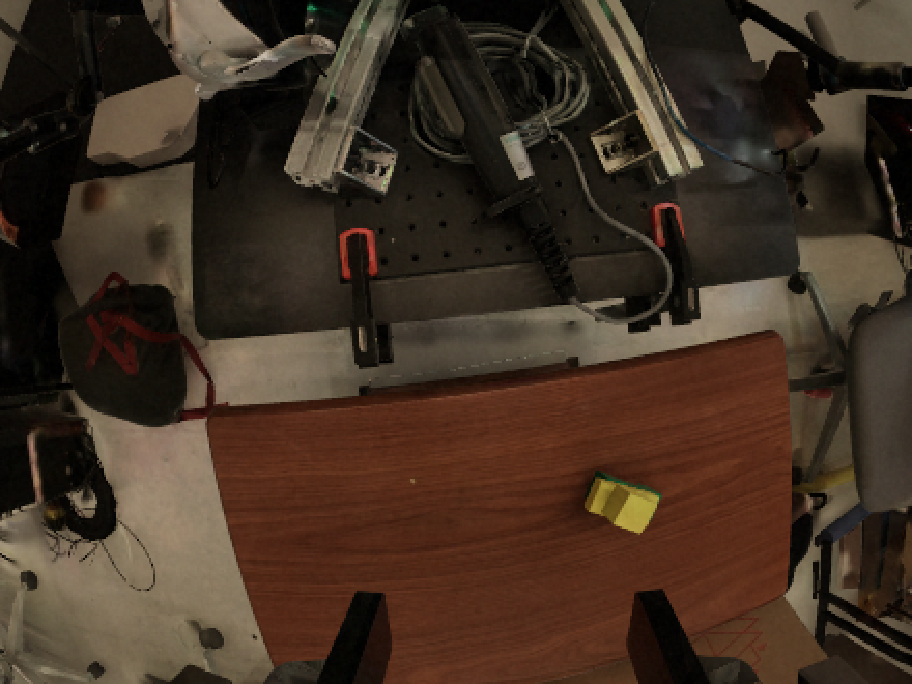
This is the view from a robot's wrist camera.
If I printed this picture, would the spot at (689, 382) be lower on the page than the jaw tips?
No.

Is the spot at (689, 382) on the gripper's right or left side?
I'd say right.

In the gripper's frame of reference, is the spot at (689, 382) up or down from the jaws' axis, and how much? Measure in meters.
Move 0.028 meters down.

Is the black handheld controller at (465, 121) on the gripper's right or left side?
I'd say left.

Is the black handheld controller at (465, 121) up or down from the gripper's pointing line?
The gripper should go up.

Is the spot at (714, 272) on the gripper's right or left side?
I'd say right.

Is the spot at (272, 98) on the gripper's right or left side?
I'd say left.

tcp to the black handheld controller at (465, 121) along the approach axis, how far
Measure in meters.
About 0.252 meters, forward only.

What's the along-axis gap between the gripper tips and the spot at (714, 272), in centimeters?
Around 32.5 centimeters forward.

